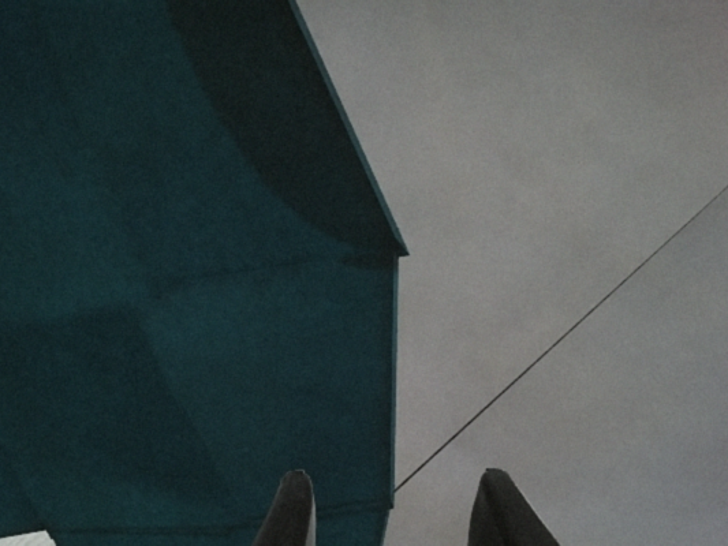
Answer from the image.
How far is the surface at (430,189) located from the surface at (428,122)?
a. 1.4 inches b. 0.7 inches c. 1.0 inches d. 2.0 inches
d

Depth of the surface at (428,122) from the viewer?
a. 10.7 inches b. 17.8 inches
b

Compared with the surface at (486,240), is the surface at (675,75) closer to the camera?
a. No b. Yes
b

Nearer to camera: the surface at (455,344), or the surface at (506,14)?
a. the surface at (506,14) b. the surface at (455,344)
a

Does the camera see the surface at (430,189) at a greater distance than the surface at (525,482)?
a. Yes b. No
b

